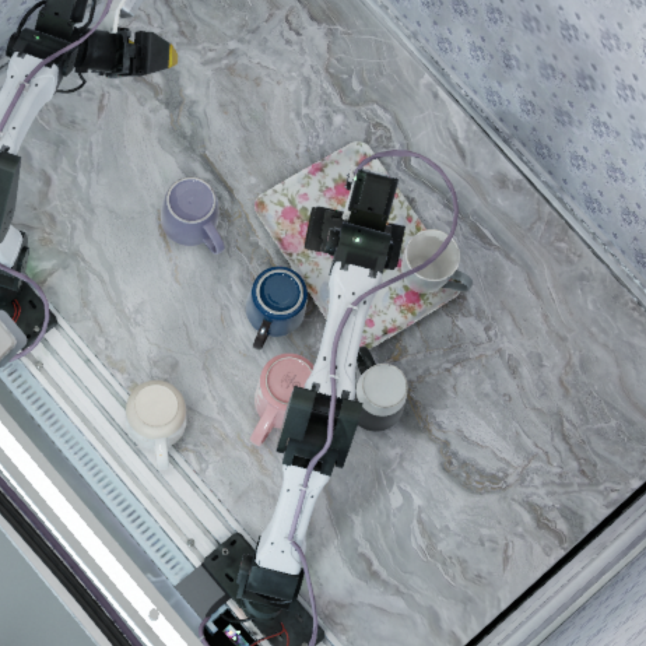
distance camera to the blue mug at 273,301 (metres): 2.56
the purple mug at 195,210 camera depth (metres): 2.58
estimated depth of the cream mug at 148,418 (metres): 2.48
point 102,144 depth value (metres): 2.68
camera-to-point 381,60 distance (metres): 2.78
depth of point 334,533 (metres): 2.55
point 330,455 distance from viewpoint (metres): 2.23
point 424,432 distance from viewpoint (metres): 2.61
